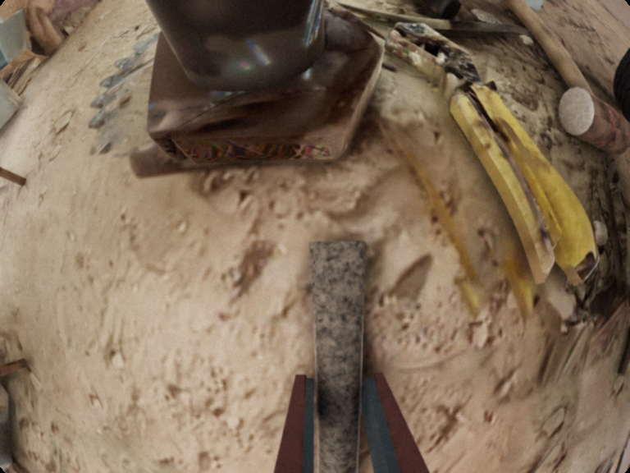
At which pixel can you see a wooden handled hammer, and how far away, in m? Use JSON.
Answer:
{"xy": [590, 110], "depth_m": 0.115}

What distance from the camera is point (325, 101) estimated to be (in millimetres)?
118

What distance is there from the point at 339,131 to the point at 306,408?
11.2 cm

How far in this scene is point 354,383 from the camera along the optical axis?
9.3 centimetres

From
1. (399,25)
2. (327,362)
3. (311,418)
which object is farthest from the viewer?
(399,25)

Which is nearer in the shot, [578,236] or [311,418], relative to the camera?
[311,418]

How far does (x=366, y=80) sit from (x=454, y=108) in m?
0.050

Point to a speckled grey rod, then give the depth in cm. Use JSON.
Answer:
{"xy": [343, 342], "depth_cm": 9.7}

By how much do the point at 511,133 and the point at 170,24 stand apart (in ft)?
0.596

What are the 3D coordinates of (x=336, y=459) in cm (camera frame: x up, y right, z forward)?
(-9.0, 0.9, 8.2)

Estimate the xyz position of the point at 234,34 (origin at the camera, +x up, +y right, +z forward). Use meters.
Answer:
(0.082, -0.033, 0.084)

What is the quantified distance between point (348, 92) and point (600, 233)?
8.54 inches

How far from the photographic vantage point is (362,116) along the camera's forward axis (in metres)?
0.142

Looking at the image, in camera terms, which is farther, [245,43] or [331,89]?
[331,89]

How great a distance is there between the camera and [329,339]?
0.321 feet

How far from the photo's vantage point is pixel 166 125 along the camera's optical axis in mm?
114

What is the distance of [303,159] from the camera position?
0.134 m

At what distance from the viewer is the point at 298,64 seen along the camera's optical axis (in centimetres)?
11.5

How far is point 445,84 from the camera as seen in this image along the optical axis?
5.35 inches
